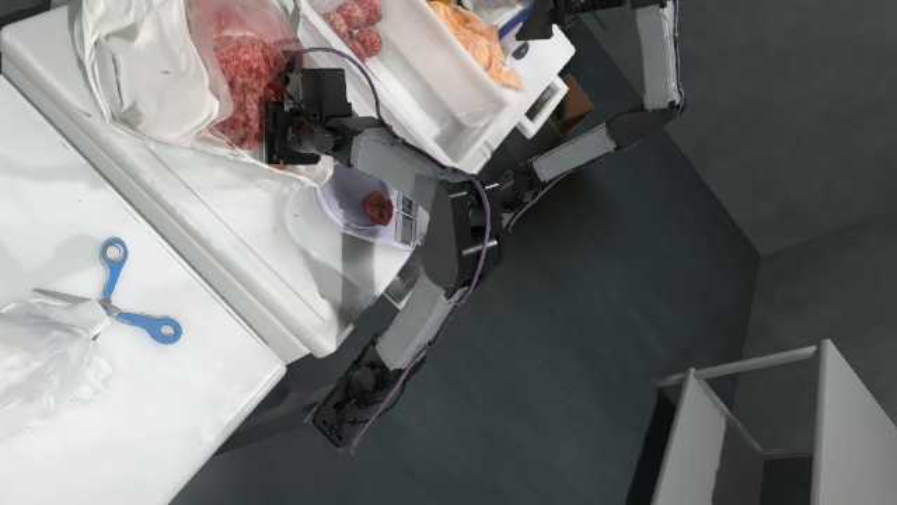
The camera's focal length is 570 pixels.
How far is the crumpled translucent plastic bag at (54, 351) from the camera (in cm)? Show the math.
Actual size ~ 15.8 cm
Edge pixels: (53, 303), (56, 419)
Size in pixels = sqrt((56 - 53)**2 + (419 - 303)**2) = 116 px
Depth = focal length * actual size / size in pixels = 570 * 15.8 / 116 = 77.6 cm
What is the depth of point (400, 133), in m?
1.161
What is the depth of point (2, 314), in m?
0.722
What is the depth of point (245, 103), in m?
0.939
